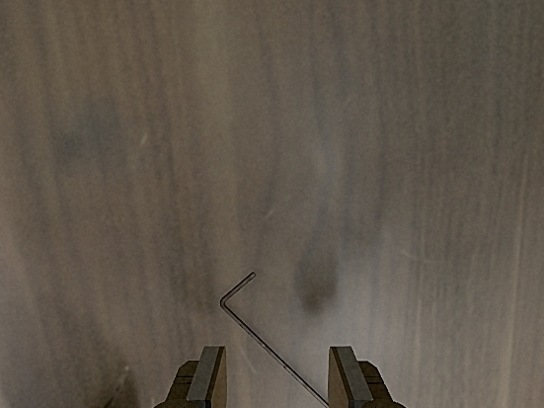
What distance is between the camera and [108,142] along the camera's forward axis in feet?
0.605

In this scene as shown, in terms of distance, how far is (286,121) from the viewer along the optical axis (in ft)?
0.603

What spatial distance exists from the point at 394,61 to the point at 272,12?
0.146 feet

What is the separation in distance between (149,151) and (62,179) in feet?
0.111

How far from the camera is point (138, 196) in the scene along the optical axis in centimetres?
18.7

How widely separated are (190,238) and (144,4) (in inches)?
3.17

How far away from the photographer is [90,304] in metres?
0.193

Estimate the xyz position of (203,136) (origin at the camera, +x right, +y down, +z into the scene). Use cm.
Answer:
(-2.5, -2.3, 18.4)

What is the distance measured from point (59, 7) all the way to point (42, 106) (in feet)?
0.107

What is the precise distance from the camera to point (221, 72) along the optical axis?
0.181m

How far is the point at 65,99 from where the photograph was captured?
182mm

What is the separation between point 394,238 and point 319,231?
29 millimetres

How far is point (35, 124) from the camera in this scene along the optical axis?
0.601 ft

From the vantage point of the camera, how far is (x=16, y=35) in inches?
7.06

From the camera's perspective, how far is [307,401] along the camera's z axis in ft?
0.654

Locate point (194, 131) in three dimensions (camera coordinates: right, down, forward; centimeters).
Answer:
(-2.8, -2.4, 18.4)

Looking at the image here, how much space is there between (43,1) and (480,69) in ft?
0.490

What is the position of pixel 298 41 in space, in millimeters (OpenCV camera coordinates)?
(9, -54, 180)
